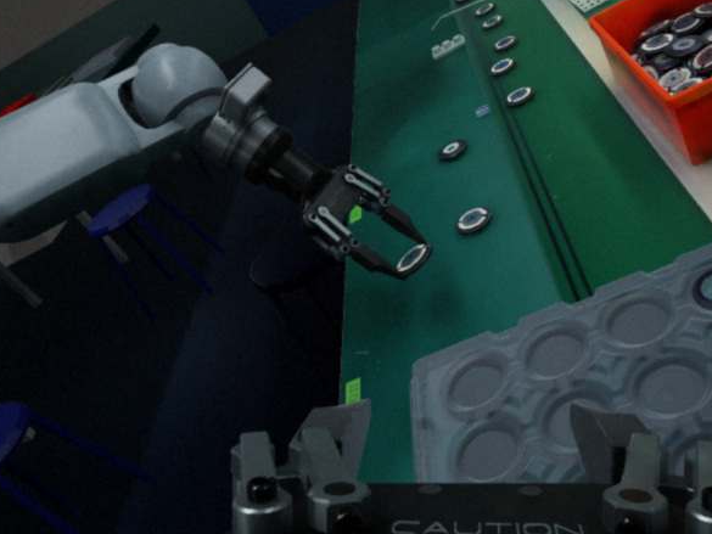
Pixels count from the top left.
> Please tell me the depth of the point at (391, 380) as seen from the camera. Tell me briefly.
From where the picture was taken, the point at (391, 380) is about 73.7 cm away.
> Please tell me the depth of the point at (649, 157) as seen from the camera. Tell me briefly.
From where the picture was taken, the point at (649, 157) is about 78.8 cm away.
> Please tell me the depth of the point at (279, 472) as seen from the camera. Tell me briefly.
From where the picture was taken, the point at (279, 472) is about 16.7 cm away.
